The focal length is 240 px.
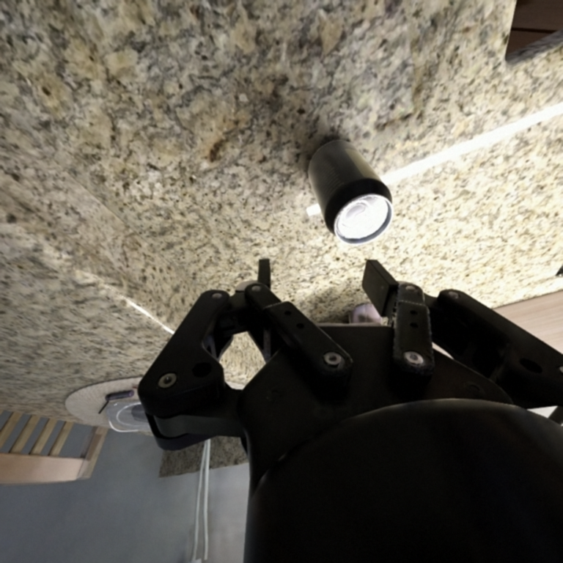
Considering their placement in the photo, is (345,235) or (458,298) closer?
(458,298)

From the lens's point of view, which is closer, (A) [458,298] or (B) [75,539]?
(A) [458,298]

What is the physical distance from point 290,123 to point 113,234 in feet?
0.853

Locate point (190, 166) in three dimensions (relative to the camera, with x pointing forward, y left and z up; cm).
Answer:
(29.4, 10.9, 13.9)

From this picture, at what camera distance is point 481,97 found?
269 mm

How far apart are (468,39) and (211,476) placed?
1053 millimetres

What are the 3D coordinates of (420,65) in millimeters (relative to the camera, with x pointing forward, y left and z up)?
(243, -139, 216)

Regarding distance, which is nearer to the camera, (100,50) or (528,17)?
(100,50)

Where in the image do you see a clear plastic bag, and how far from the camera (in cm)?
[135,416], 52.9 cm

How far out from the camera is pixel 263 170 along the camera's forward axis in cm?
30.6

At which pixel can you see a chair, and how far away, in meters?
(16, 471), 0.639 meters

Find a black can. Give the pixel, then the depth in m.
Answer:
(341, 190), 0.217 m

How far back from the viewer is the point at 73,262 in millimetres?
251

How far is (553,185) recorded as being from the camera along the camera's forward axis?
36.2cm

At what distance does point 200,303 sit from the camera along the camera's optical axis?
0.106 metres

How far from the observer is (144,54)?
0.219 m

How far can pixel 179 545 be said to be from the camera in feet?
2.213

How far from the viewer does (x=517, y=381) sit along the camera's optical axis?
0.256ft

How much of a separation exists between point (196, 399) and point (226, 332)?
0.047 metres

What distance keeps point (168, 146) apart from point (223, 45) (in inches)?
4.40
